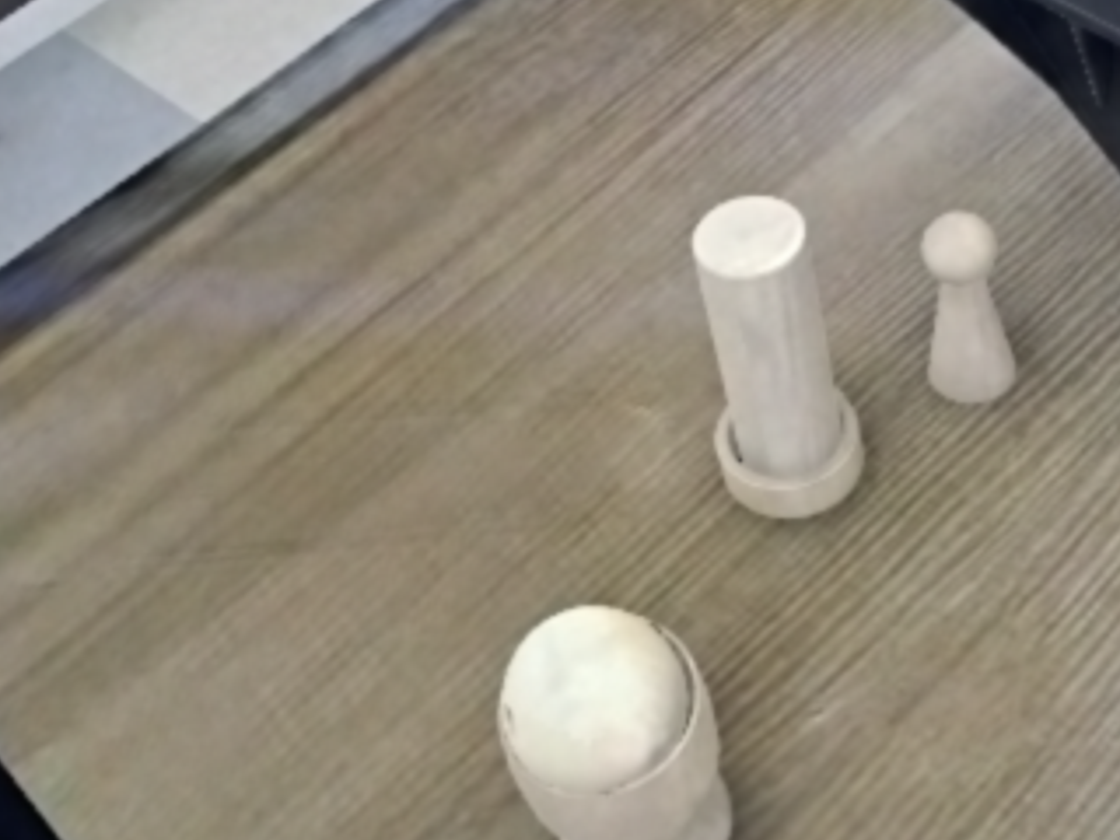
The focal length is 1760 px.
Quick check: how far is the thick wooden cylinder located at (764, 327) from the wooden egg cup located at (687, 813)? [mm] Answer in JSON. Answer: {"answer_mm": 117}
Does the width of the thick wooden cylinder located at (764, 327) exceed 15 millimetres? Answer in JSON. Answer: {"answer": true}
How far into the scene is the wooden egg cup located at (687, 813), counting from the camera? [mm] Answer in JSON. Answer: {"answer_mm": 392}
